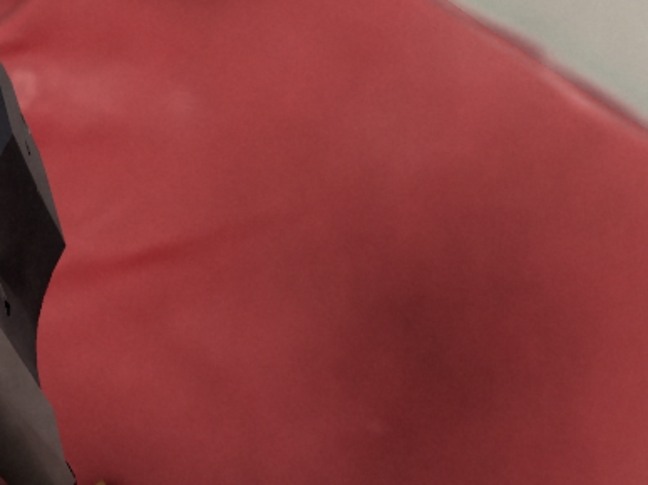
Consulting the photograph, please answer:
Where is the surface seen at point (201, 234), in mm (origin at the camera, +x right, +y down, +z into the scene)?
(-45, -3, 372)

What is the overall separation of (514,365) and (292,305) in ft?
0.270

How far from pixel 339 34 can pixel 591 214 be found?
0.123 metres

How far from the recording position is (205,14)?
0.404m

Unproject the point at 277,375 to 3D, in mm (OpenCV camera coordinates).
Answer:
(-16, 47, 351)

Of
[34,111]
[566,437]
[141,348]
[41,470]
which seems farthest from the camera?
[34,111]

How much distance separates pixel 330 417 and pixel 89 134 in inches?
5.68

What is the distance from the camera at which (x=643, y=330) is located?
0.345m

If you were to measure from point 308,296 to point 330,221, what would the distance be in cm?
3.0

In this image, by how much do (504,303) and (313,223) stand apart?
0.076m

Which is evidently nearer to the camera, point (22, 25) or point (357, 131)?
point (357, 131)

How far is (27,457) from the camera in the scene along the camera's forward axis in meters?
0.097

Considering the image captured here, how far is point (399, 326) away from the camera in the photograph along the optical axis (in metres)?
0.353

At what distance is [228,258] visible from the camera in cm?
36.8

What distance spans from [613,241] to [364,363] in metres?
0.102

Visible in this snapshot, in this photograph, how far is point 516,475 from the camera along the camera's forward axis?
0.332m

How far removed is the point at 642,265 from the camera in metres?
0.354

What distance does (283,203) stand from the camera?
0.373 metres

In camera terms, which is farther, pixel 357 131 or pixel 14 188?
pixel 357 131

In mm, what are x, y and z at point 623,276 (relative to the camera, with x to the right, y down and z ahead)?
(109, 12, 353)

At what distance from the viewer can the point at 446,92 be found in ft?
1.259

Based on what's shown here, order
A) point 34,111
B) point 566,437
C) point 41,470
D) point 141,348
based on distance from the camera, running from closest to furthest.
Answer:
point 41,470 < point 566,437 < point 141,348 < point 34,111

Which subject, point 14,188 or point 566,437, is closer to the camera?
point 14,188
